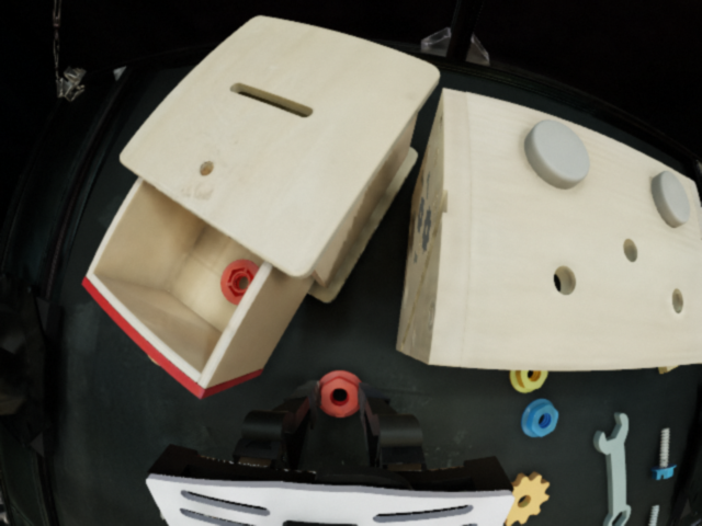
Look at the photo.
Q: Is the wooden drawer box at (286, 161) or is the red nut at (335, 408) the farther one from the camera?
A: the red nut
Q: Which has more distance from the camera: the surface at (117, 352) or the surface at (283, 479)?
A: the surface at (117, 352)
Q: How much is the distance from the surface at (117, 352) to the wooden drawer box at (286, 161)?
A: 250 mm
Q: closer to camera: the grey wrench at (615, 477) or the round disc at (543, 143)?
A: the round disc
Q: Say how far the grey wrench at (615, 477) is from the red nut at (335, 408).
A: 301 mm
